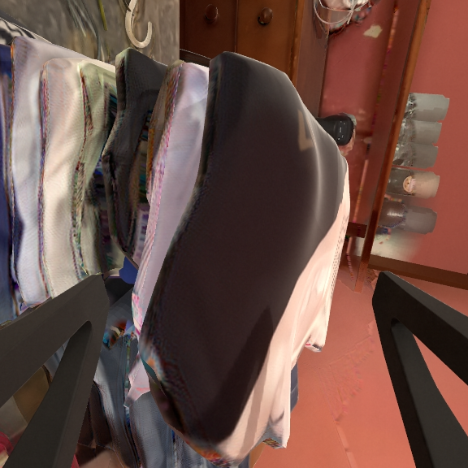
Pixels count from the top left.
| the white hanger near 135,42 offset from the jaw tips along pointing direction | 40.4 cm |
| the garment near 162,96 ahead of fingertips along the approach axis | 9.4 cm |
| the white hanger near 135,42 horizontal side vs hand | Left |
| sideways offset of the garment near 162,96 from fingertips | Left: 3.7 cm |
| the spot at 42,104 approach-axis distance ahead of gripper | 13.6 cm |
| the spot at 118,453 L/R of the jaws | Left |
